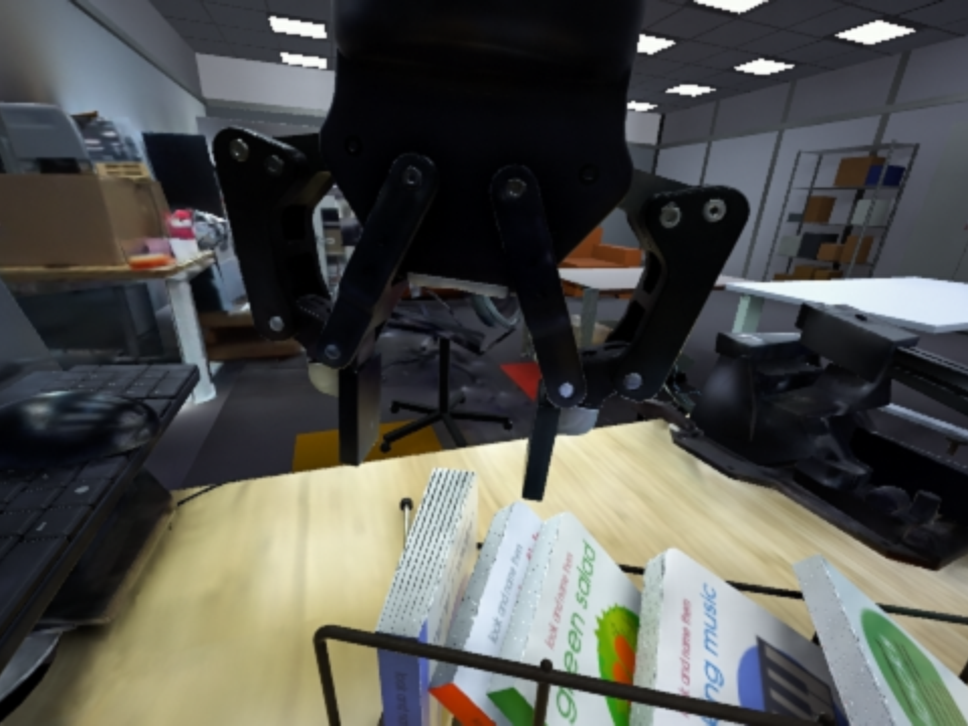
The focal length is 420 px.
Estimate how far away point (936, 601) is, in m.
0.26
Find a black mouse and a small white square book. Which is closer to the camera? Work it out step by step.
Black mouse: pixel (35, 444), depth: about 23.4 cm
Small white square book: pixel (892, 680), depth: about 15.0 cm
Comparison: 15.0 < 23.4
Closer: small white square book
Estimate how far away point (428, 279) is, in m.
0.12
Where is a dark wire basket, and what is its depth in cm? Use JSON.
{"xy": [456, 656], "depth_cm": 11.3}
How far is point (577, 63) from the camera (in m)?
0.09
